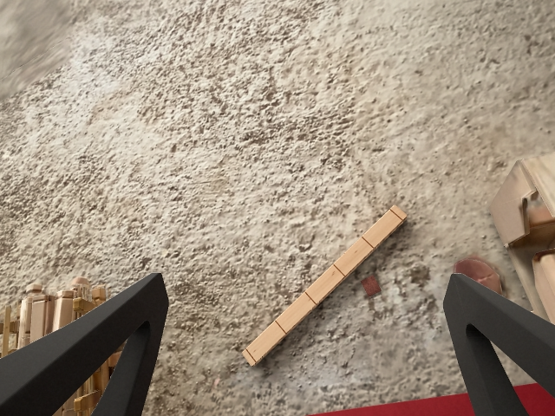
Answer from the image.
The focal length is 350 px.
Now determine: the surface at column 522, row 204 or the segmented wooden slat seen at column 327, row 278, which is farther from the camera? -> segmented wooden slat seen at column 327, row 278
I need to know: is the surface at column 15, row 332 over 37 cm from the camera? -> yes
Taking 60 cm as the threshold, is the surface at column 101, row 291 beyond it from the camera? -> yes
Determine the additional camera distance of the surface at column 148, row 331 over the surface at column 44, row 385. Give it in centimetres. A rough figure will do. Leave out the unit. -> 4
Guess how far the surface at column 75, row 323 is from the lens. Give it in centimetres. A rough figure will do. Leave out the unit. -> 8
Distance, the segmented wooden slat seen at column 327, row 278 to the surface at column 44, row 385? Give it in centimetres. A rough figure will do. Leave out the unit. -> 65
Distance from the surface at column 17, row 383 to the surface at column 75, row 323? Give it in centimetres. A rough figure will do. Leave out the unit. -> 2
